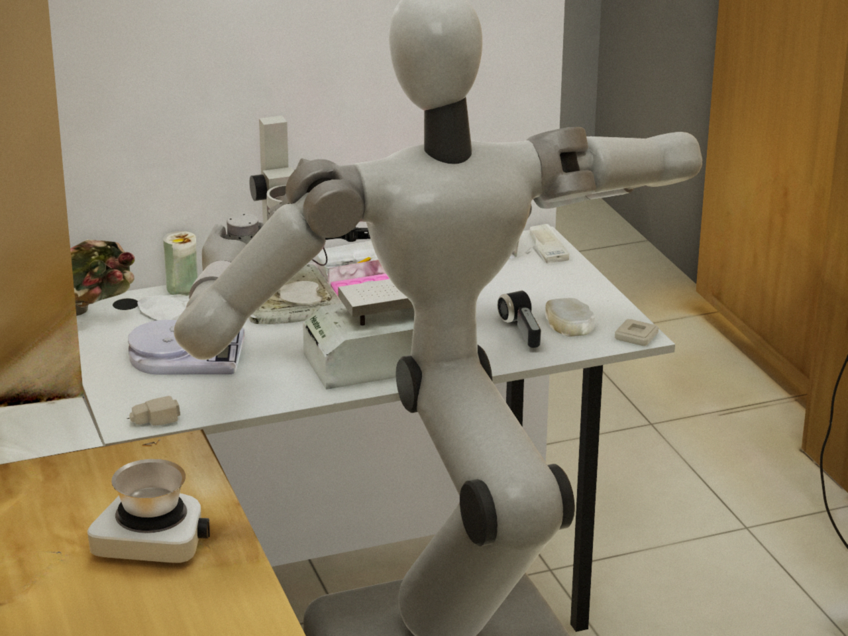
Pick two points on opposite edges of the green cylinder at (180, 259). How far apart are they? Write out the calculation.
True size ≈ 12.9 cm
Edge pixels: (179, 231), (182, 294)
Size in pixels = √((182 − 179)² + (294 − 231)²) = 63 px
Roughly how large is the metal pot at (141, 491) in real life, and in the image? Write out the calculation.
True size ≈ 10.7 cm
Edge pixels: (113, 488), (180, 488)
Size in pixels = 180 − 113 = 67 px
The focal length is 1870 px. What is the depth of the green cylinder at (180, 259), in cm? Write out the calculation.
Distance = focal length × true size / size in pixels = 1870 × 12.9 / 63 = 382.9 cm
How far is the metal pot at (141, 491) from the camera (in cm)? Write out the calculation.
Distance = focal length × true size / size in pixels = 1870 × 10.7 / 67 = 298.6 cm
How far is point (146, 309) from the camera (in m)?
3.77
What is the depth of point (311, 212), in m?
3.09
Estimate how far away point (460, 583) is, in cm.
329.6
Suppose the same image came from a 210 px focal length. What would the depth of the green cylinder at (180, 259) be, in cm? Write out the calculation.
Distance = focal length × true size / size in pixels = 210 × 12.9 / 63 = 43.0 cm
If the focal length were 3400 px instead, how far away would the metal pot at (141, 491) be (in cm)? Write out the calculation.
Distance = focal length × true size / size in pixels = 3400 × 10.7 / 67 = 543.0 cm
